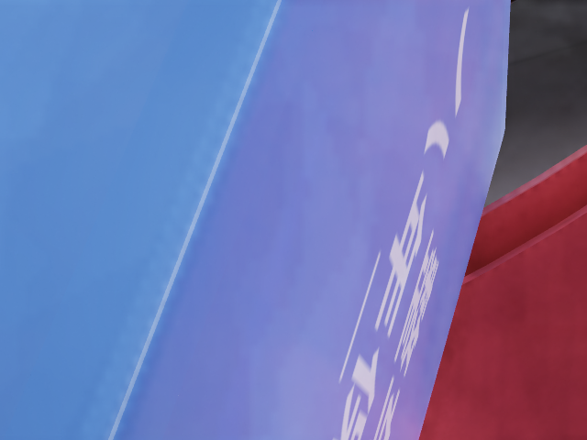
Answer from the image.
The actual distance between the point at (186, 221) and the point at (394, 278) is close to 12.6 centimeters.
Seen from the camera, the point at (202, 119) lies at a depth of 9.2 centimeters.
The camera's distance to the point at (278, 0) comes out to 9.6 centimeters.
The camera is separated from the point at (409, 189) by 19.8 centimeters.
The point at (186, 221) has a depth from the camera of 8.8 centimeters.
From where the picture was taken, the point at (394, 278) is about 20.7 centimeters away.
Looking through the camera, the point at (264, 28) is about 9.5 centimeters away.
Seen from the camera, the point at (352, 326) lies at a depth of 17.3 centimeters.
